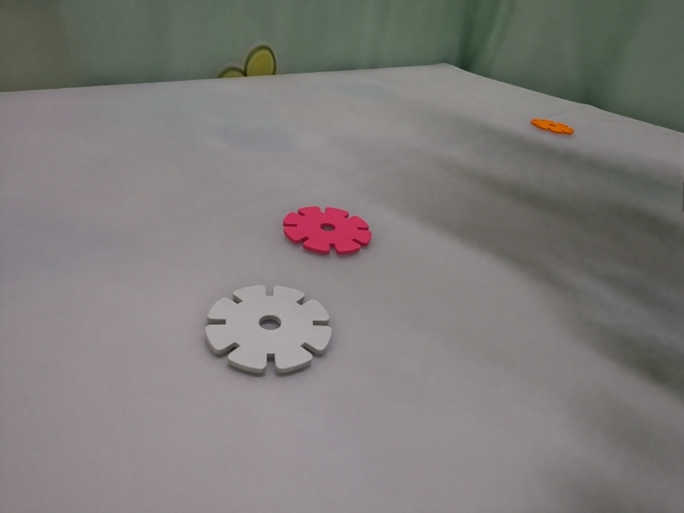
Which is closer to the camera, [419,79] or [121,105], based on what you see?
[121,105]

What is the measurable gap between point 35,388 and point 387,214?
13.3 cm

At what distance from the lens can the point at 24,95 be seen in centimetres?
24.7

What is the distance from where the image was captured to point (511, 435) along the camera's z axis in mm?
103

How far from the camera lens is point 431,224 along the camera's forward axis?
7.38 inches

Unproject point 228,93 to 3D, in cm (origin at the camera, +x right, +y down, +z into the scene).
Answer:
(-7.7, -11.0, 30.9)

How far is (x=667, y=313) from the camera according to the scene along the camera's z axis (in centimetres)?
15.6

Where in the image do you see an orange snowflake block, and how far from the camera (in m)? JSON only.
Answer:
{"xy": [544, 125], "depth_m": 0.352}

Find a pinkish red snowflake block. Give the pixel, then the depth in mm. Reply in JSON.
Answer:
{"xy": [320, 240], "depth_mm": 158}

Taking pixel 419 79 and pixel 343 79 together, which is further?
pixel 419 79

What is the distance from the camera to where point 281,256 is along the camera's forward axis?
15.2 centimetres

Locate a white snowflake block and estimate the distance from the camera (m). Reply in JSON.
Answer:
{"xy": [246, 319], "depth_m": 0.119}

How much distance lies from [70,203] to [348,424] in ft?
0.416

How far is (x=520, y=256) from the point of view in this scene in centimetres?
17.5

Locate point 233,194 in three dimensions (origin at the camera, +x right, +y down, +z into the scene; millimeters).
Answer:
(-44, -25, 184)

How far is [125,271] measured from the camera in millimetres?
133

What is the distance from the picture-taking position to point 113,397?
3.82 inches

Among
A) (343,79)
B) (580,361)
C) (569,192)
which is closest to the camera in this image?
(580,361)

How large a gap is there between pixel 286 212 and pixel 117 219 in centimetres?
5.9

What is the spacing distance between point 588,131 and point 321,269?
31.6 cm
